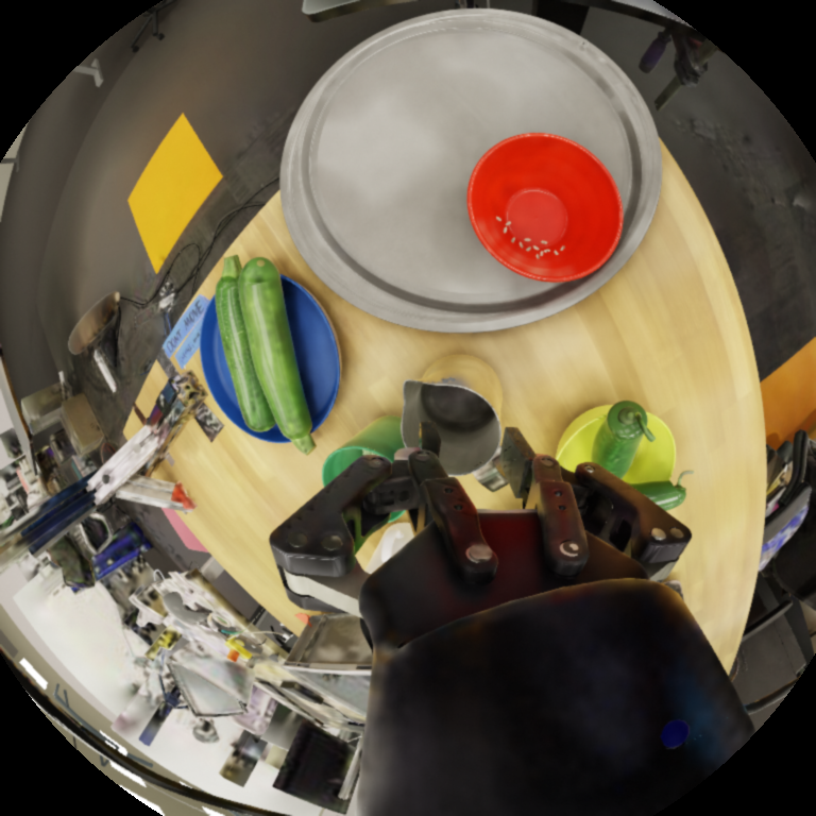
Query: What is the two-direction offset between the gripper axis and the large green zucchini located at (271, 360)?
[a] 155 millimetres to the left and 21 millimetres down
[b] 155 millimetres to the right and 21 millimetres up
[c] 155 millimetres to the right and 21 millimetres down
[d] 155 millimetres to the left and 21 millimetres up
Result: [d] 155 millimetres to the left and 21 millimetres up
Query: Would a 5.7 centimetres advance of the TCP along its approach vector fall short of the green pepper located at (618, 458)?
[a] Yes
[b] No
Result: [b] No
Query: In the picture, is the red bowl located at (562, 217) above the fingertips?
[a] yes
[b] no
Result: [a] yes
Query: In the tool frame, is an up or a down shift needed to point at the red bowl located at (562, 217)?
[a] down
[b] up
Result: [b] up
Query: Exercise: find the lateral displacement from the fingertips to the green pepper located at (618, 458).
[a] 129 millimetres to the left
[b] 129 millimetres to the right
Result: [b] 129 millimetres to the right
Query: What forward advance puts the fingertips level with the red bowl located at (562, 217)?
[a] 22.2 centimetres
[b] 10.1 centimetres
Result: [b] 10.1 centimetres
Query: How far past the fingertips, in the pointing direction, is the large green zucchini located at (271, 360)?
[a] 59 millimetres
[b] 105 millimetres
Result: [b] 105 millimetres
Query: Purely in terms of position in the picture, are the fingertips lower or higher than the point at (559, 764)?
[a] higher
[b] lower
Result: [a] higher
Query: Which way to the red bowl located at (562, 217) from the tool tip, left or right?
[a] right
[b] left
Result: [a] right
